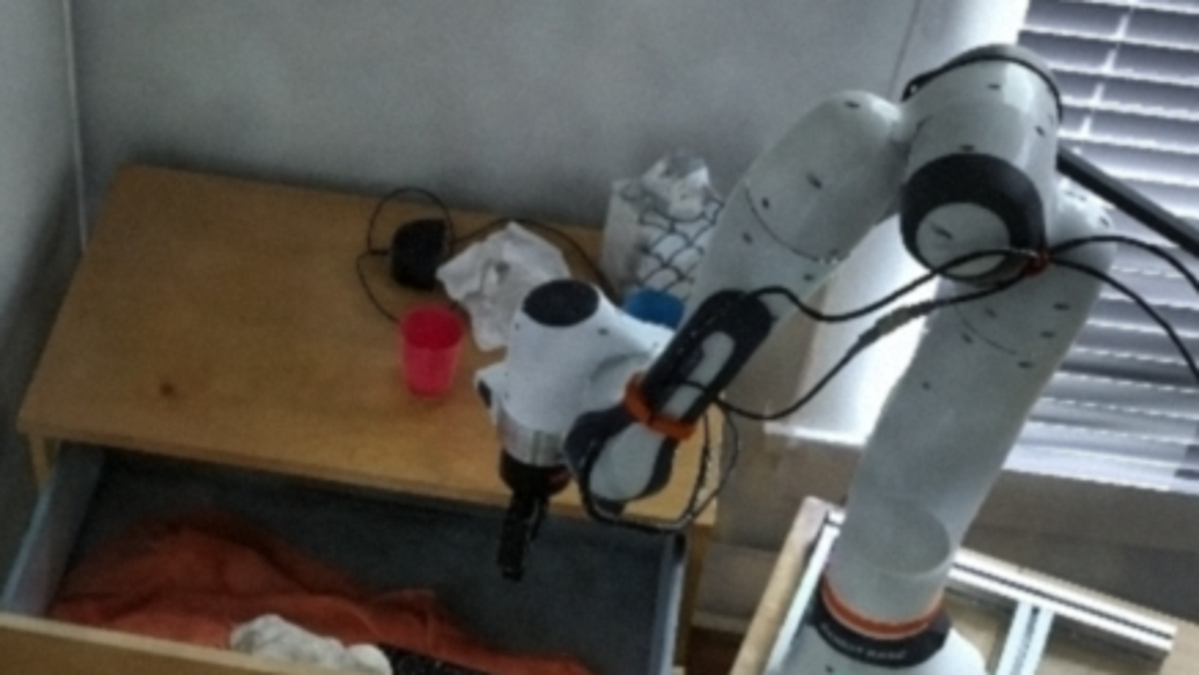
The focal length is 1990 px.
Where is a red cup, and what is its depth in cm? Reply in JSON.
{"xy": [440, 333], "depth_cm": 233.9}
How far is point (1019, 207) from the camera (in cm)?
147.4
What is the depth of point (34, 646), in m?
2.170
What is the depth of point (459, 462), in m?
2.275
